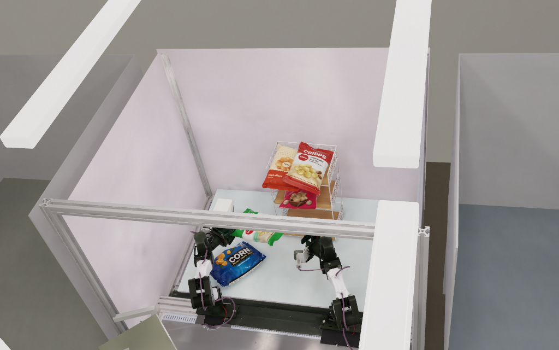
Say the depth of the red chips bag located at (311, 172). (in feet) Just the number.
Answer: 9.1
How much distance separates the camera from the surface at (351, 300) in feet? Just the number.
Answer: 7.8
From this vantage point, how far off is the surface at (296, 168) in feet? Just the number.
Answer: 9.1
i need the depth for the surface at (336, 278)
(in feet) Just the number.
Answer: 8.2
